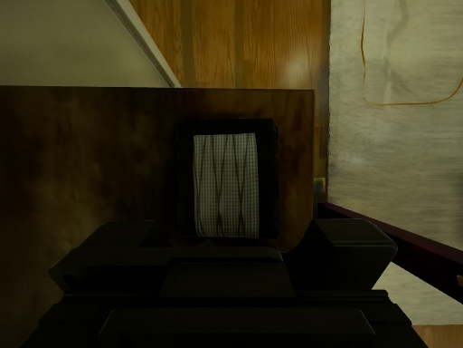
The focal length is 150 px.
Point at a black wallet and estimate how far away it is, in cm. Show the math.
Position in the image: (221, 201)
Opposite edges: (227, 117), (228, 237)
Size in pixels = √((228 − 227)² + (237 − 117)²) = 120 px
Real size ≈ 10.7 cm
Distance from the camera = focal length × real size / size in pixels = 150 × 10.7 / 120 = 13.4 cm
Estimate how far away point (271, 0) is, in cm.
88.7
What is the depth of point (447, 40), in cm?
88.0
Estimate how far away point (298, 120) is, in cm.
15.5
